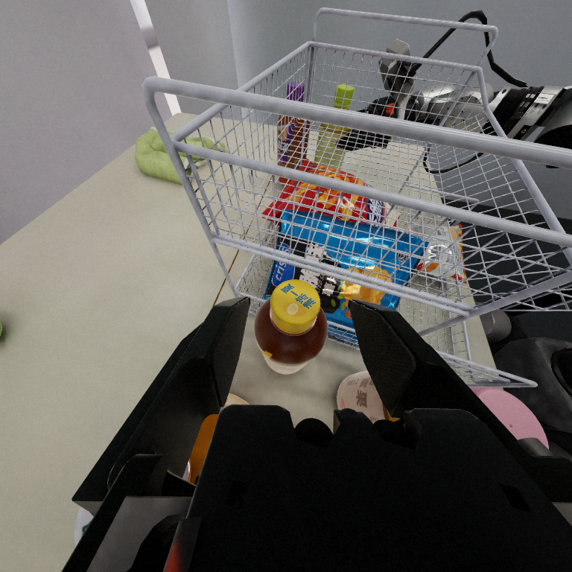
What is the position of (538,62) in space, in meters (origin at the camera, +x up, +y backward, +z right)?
(1.108, -0.904, 1.252)

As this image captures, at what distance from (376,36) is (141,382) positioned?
67.08 inches

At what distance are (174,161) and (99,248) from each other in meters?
0.360

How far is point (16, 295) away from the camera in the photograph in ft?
0.890

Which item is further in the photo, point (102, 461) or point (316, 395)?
point (316, 395)

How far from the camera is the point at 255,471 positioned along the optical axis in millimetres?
18

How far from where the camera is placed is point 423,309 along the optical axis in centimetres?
28.6

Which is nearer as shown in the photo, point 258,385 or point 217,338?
point 217,338

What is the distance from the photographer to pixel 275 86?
1.176m

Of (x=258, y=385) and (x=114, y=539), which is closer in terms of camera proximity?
(x=114, y=539)

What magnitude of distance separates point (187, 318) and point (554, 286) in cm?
32.1

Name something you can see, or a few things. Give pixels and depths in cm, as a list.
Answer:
- white wire basket (292, 109): 5.7 cm
- yellow-capped dark drink bottle (284, 360): 12.6 cm

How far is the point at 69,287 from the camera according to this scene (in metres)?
0.280

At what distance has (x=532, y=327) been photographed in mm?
1085

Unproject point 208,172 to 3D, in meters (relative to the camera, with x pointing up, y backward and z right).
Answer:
(0.278, -0.446, -0.189)

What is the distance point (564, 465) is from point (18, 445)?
0.389 metres

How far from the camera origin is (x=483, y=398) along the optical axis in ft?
0.266

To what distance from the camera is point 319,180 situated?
0.076 meters
